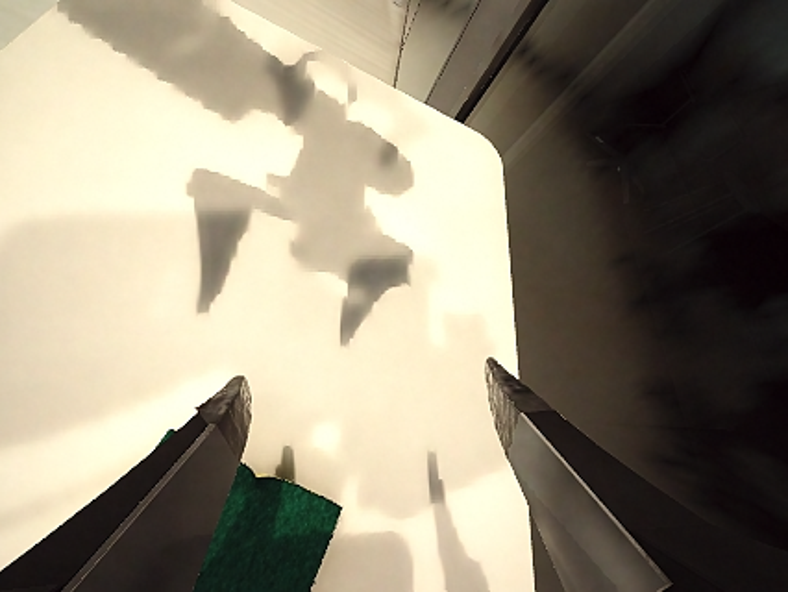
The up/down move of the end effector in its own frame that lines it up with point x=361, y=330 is 55mm down.
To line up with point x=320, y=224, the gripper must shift left.
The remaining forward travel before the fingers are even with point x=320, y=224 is 169mm.
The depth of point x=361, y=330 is 225mm.
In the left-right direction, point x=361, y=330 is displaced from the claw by 11mm to the left.
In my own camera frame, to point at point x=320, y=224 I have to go up.
